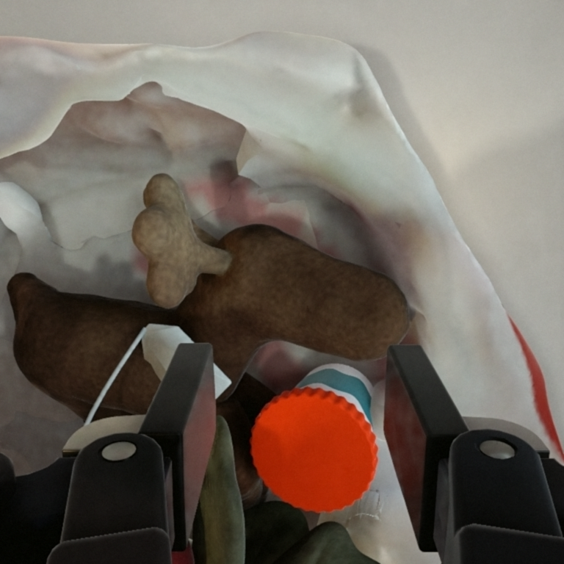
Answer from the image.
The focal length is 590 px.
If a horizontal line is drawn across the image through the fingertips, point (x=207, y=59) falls above it.
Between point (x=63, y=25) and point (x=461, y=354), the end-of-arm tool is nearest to point (x=461, y=354).
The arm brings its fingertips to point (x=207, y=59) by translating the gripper 1.1 inches to the left, 2.9 inches up and 3.4 inches forward.
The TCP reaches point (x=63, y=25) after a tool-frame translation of 4.3 inches to the left, 3.8 inches up and 7.6 inches forward.
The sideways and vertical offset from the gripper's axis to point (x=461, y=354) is 2.6 inches to the right and 1.3 inches down.
